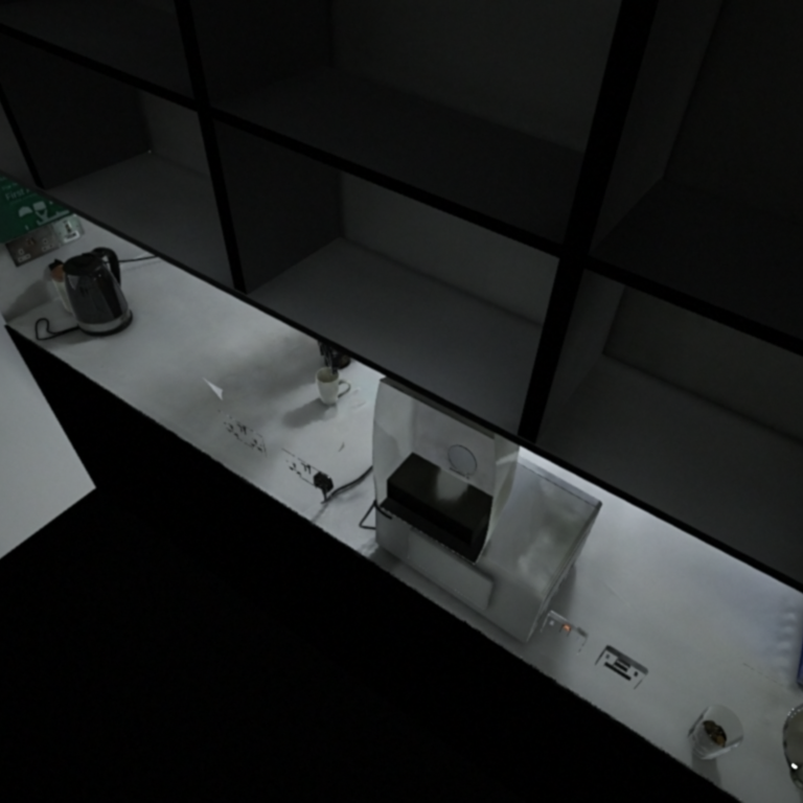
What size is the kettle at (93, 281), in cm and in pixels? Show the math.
Actual size ~ 24.9 cm
Endpoints: (87, 252), (104, 331)
Apparent size = sqrt((104 - 87)**2 + (331 - 252)**2) = 81 px
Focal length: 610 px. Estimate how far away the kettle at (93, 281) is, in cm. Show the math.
Distance = focal length * actual size / apparent size = 610 * 24.9 / 81 = 187.5 cm
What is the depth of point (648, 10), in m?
0.526
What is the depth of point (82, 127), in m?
1.321
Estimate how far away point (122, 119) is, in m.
1.389
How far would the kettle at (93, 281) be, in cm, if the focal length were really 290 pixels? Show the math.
Distance = focal length * actual size / apparent size = 290 * 24.9 / 81 = 89.1 cm
